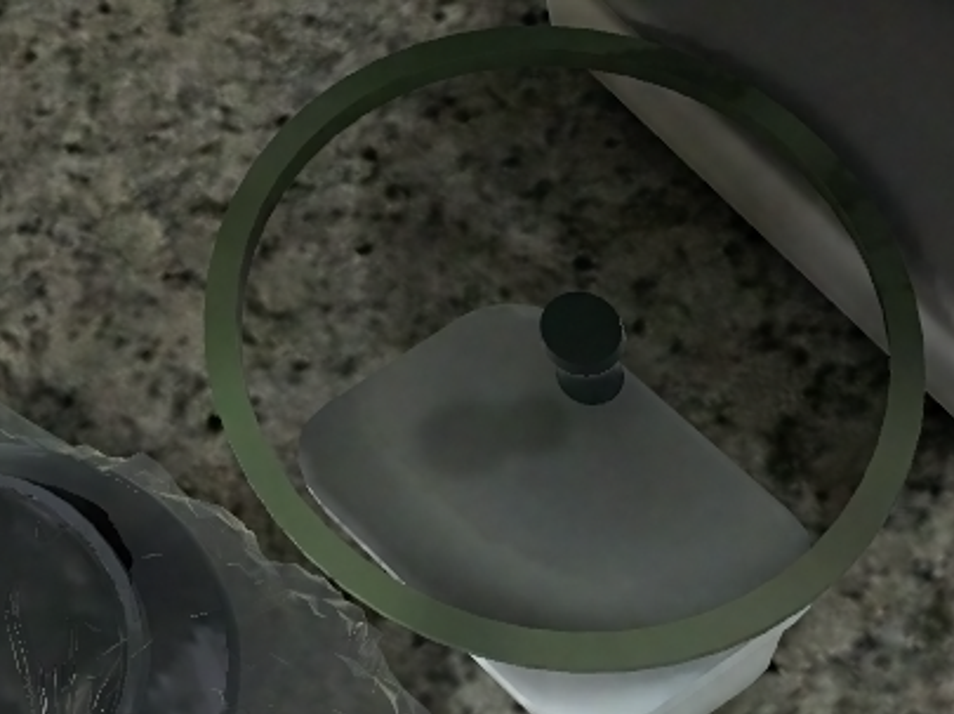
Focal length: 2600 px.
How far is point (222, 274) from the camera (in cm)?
64.8
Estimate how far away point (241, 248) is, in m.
0.65
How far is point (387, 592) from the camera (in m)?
0.60
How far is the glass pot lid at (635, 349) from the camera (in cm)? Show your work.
Real size ≈ 17.5 cm
Edge pixels: (204, 349), (923, 349)
Apparent size = 923 − 204 = 719 px
Distance from the camera = focal length × real size / apparent size = 2600 × 17.5 / 719 = 63.3 cm
